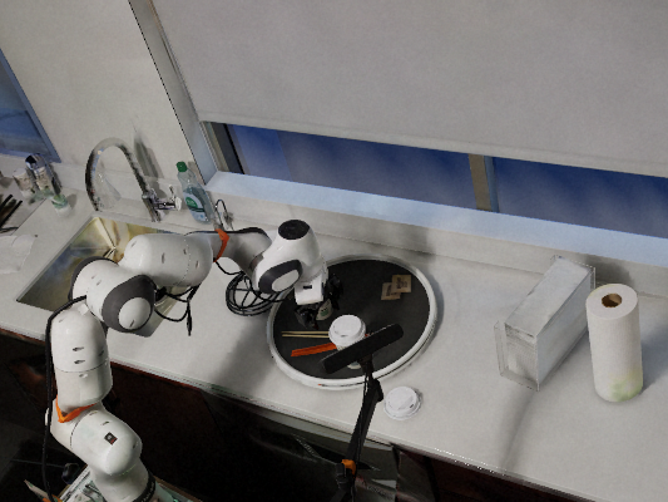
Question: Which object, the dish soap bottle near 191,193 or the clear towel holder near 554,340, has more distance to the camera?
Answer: The dish soap bottle

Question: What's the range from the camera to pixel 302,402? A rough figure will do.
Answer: 2.3 m

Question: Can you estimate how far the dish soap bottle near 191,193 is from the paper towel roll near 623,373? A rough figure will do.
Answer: 1.4 m

